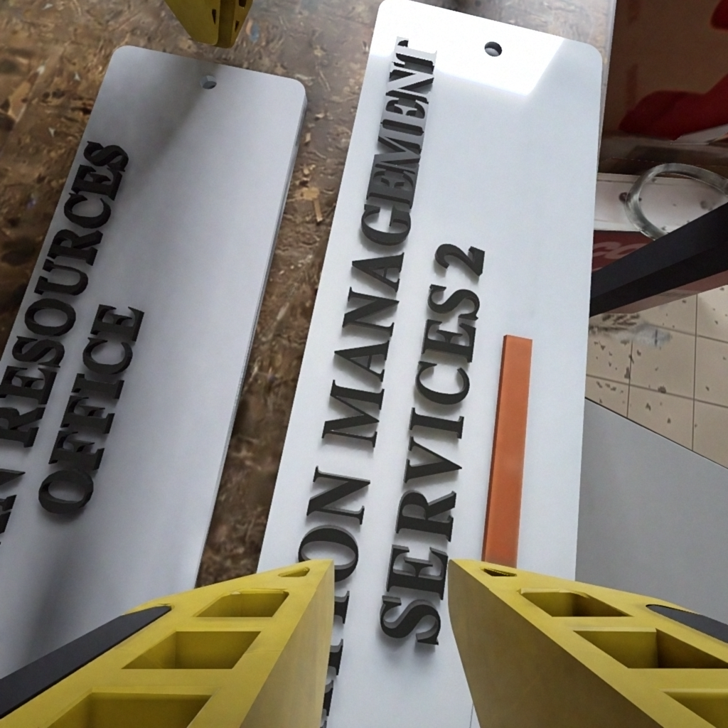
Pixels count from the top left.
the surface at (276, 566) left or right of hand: left
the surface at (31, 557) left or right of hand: left
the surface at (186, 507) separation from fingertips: 128 mm
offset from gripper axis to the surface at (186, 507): 101 mm left, 19 mm down
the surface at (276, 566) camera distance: 104 mm
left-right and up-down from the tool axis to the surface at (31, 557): 174 mm left, 41 mm down
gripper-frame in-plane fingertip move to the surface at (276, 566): 41 mm left, 24 mm down
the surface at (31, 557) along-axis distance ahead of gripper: 70 mm
